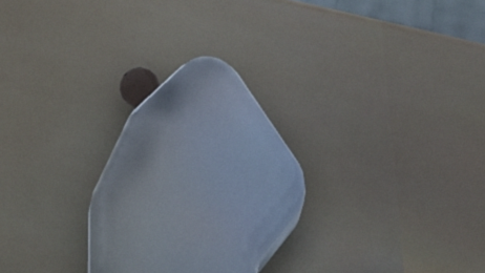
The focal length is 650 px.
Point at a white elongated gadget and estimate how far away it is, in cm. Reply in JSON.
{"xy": [193, 255], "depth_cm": 15.8}
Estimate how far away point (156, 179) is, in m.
0.171
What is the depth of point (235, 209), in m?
0.166
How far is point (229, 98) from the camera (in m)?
0.189
